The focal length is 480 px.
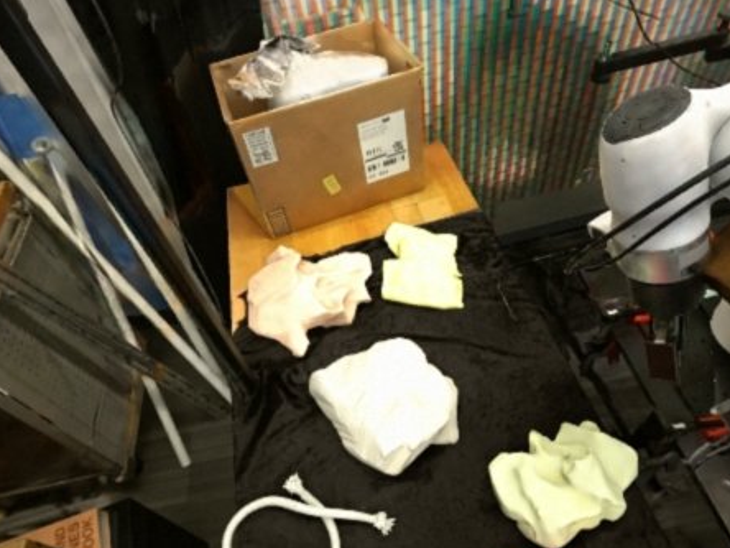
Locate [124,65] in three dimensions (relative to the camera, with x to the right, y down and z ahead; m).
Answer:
(-0.560, -0.487, 1.131)

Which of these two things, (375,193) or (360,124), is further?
(375,193)

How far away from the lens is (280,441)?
799 mm

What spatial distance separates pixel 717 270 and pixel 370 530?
0.560 meters

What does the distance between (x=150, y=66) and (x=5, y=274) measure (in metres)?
0.555

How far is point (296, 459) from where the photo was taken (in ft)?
2.542

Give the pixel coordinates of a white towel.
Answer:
(388,399)

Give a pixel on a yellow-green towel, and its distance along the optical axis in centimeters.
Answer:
(429, 264), 94.3 centimeters

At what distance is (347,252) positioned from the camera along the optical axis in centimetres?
105.3

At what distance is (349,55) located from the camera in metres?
0.978

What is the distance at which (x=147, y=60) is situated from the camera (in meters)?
1.121

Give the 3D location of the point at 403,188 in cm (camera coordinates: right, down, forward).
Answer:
(9.2, -20.4, 113.5)

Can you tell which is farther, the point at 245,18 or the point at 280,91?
the point at 245,18

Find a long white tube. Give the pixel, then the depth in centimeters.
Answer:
[38,199], 127.8 centimeters

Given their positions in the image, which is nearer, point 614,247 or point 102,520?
point 614,247

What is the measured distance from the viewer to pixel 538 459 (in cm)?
68.0

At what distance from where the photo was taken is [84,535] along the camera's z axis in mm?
1053

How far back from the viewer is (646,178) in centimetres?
41.0

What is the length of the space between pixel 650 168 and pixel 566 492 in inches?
17.72

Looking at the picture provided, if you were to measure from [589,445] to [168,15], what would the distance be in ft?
3.953
